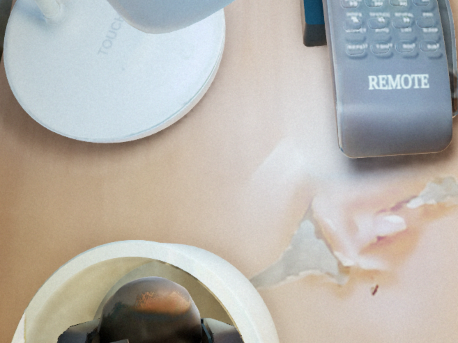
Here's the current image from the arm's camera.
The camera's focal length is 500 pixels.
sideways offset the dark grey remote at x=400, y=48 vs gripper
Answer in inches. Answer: Around 4 in right.
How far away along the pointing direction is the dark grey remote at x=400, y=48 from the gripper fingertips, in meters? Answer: Looks like 0.07 m.
